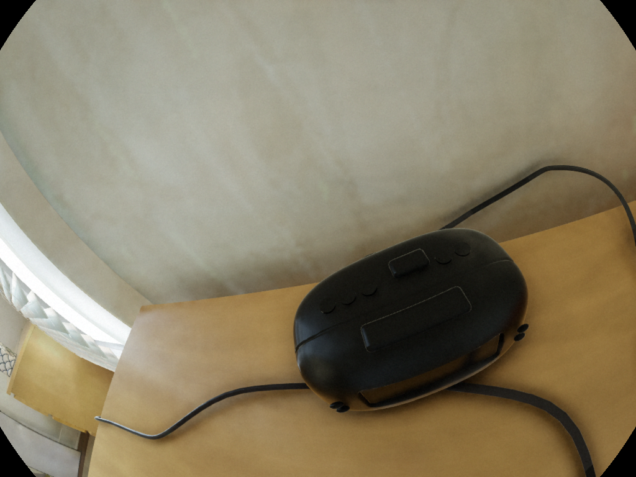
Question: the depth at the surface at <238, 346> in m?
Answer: 0.153 m or so.

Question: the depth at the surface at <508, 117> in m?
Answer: 0.111 m or so.

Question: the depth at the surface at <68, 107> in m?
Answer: 0.109 m or so.

